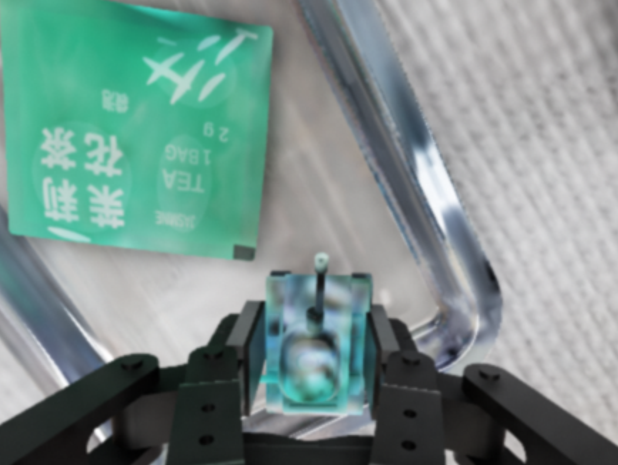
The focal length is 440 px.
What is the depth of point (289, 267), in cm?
19.1
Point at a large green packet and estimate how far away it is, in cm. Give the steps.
Pixel: (130, 127)
Edge pixels: (4, 108), (266, 137)
Size in pixels = √((266 − 4)² + (137 − 108)²) = 264 px
Real size ≈ 10.0 cm
Distance = focal length × real size / size in pixels = 440 × 10.0 / 264 = 16.7 cm
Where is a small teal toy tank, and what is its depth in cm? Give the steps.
Pixel: (329, 370)
Edge pixels: (266, 331), (364, 337)
Size in pixels = √((364 − 266)² + (337 − 331)²) = 98 px
Real size ≈ 3.2 cm
Distance = focal length × real size / size in pixels = 440 × 3.2 / 98 = 14.4 cm
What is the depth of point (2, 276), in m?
0.18
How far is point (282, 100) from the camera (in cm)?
17.3
